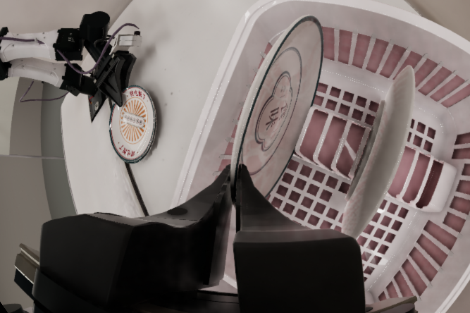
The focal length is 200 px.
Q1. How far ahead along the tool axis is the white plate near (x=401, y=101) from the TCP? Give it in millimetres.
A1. About 9 mm.

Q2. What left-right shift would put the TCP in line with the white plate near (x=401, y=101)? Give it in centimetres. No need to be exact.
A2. Just about 10 cm right.

